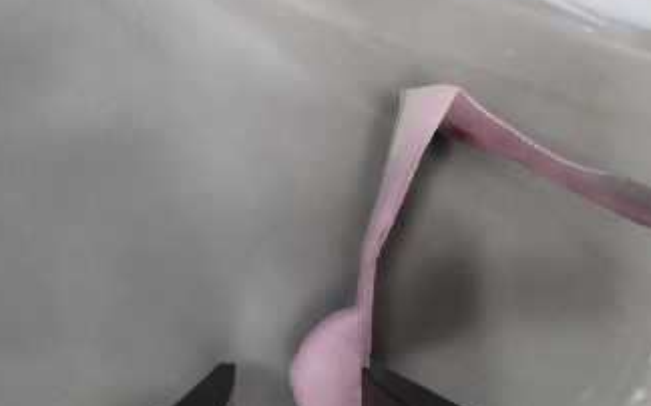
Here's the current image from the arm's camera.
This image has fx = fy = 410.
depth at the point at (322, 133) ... 11cm.
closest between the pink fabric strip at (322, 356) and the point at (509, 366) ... The pink fabric strip at (322, 356).
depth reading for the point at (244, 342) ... 11cm.
